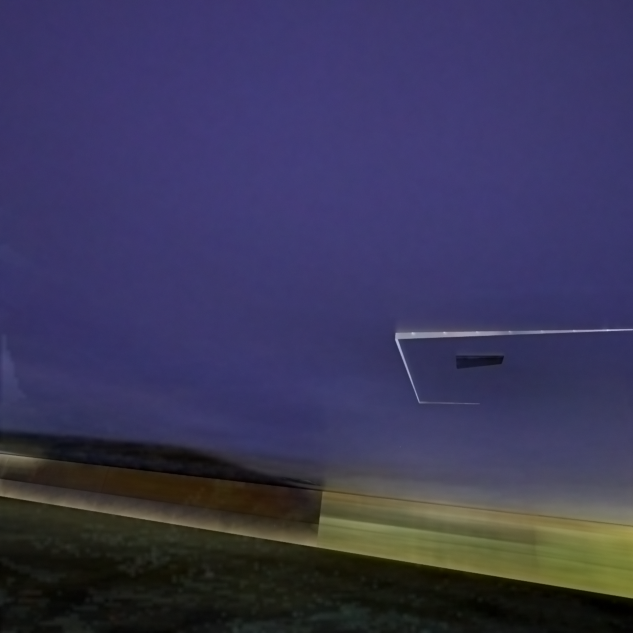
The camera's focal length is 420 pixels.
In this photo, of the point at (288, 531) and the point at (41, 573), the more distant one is the point at (288, 531).
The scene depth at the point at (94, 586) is 364 mm.
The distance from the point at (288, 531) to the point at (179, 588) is 1079 mm.
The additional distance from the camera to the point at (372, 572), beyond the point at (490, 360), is 565 mm.
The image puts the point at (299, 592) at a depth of 478 mm.
